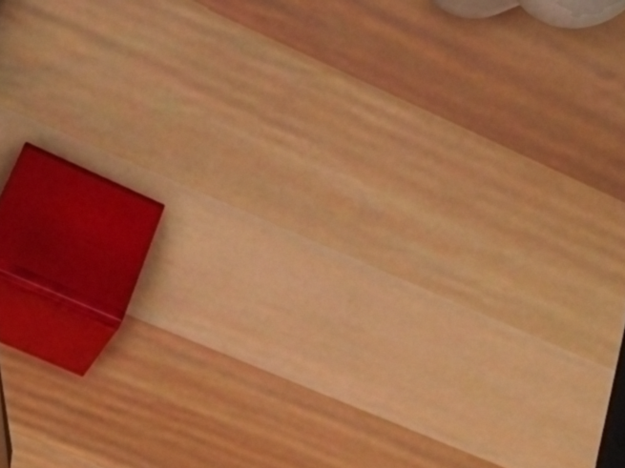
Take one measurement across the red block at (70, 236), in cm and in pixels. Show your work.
Real span ~ 3.8 cm
Edge pixels: (18, 350), (99, 174)
Span in the image = sqrt((99 - 18)**2 + (350 - 174)**2) = 194 px
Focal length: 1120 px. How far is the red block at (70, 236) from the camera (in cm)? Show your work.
Distance from the camera = focal length * real span / span in the image = 1120 * 3.8 / 194 = 21.9 cm
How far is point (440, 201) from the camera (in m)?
0.217
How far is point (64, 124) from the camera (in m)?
0.208
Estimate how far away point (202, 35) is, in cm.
20.5
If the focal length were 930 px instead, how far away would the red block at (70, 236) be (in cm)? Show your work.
Distance from the camera = focal length * real span / span in the image = 930 * 3.8 / 194 = 18.2 cm
